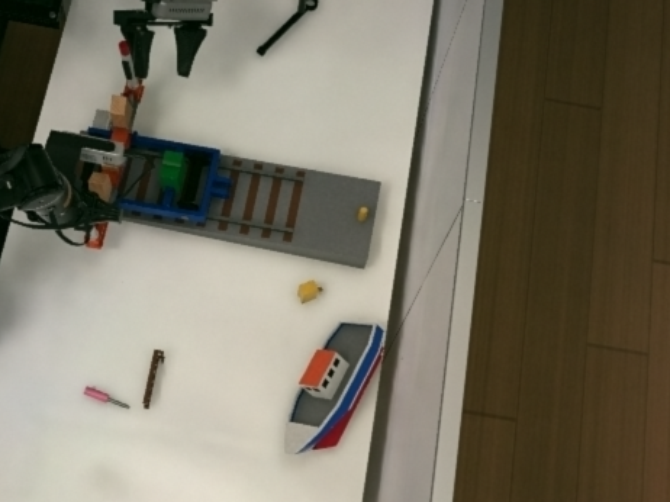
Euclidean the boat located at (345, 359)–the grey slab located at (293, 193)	1 foot
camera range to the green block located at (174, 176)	5 feet
